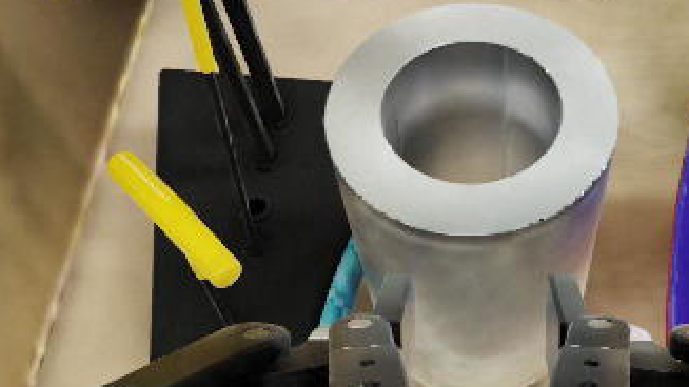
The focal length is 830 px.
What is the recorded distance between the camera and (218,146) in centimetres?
43.4

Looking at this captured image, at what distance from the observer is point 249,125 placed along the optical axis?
1.301 feet

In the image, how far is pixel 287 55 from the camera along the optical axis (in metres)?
0.52

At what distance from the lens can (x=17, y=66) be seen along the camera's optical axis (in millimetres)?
407

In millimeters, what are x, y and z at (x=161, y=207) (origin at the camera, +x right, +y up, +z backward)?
(-62, -5, -306)

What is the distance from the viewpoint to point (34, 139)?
1.380 ft

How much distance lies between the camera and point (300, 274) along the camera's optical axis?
1.309ft

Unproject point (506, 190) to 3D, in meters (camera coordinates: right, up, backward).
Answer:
(0.052, 0.001, -0.263)

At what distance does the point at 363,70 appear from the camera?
299mm

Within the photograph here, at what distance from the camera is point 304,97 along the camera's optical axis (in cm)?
43.6

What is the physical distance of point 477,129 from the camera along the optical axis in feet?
1.13
